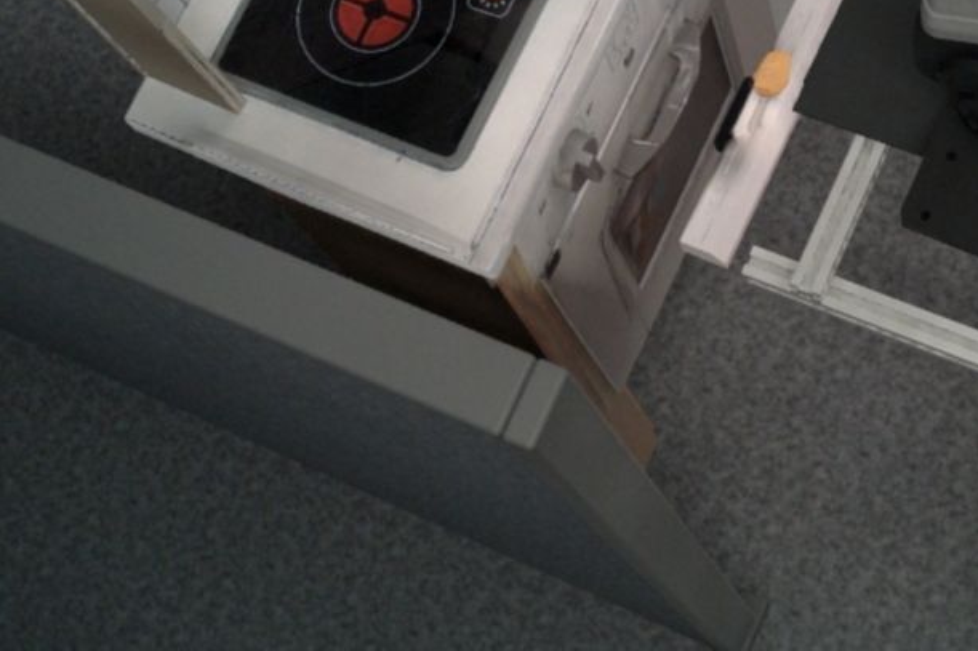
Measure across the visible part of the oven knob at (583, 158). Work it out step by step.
Actual size ≈ 3.9 cm
Edge pixels: (569, 190), (594, 137)
Size in the image = √((594 − 569)² + (190 − 137)²) = 59 px
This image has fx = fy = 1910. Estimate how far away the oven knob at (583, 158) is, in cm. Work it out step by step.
Depth = focal length × actual size ÷ size in the image = 1910 × 3.9 ÷ 59 = 126.3 cm
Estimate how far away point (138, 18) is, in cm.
112.7
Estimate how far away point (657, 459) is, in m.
1.795
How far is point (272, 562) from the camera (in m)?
1.837
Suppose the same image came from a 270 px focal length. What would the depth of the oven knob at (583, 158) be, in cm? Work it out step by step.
Depth = focal length × actual size ÷ size in the image = 270 × 3.9 ÷ 59 = 17.8 cm
